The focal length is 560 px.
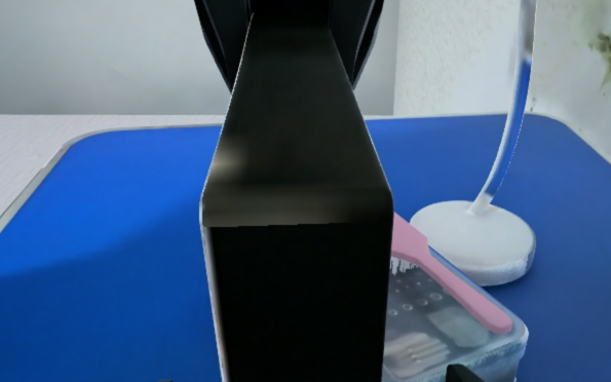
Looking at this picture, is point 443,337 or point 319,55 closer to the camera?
point 319,55

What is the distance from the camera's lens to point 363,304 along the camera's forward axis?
2.92 inches

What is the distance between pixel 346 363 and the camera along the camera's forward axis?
0.080m

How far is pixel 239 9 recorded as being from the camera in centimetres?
17.0

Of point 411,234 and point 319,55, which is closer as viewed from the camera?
point 319,55

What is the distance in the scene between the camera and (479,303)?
0.948ft

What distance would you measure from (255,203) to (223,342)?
2.2 cm

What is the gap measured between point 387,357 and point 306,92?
207 mm

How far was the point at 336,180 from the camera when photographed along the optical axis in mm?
71

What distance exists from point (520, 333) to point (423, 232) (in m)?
0.149

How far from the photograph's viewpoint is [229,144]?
0.083 metres

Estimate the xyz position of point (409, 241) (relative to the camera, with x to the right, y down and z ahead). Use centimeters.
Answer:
(6.4, 3.1, 34.2)

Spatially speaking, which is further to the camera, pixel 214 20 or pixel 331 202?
pixel 214 20

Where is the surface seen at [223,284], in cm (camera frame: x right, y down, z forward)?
(-1.1, 1.2, 7.2)

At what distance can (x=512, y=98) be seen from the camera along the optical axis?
41.4cm

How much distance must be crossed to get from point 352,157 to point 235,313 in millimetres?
26

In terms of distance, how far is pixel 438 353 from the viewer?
11.12 inches
